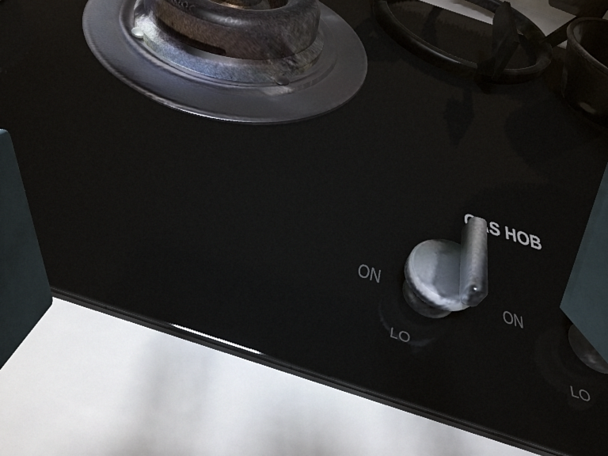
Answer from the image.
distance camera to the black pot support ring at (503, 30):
13.7 inches
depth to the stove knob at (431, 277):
8.2 inches
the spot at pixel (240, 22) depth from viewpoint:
11.1 inches
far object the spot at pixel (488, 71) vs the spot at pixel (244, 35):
The spot at pixel (488, 71)
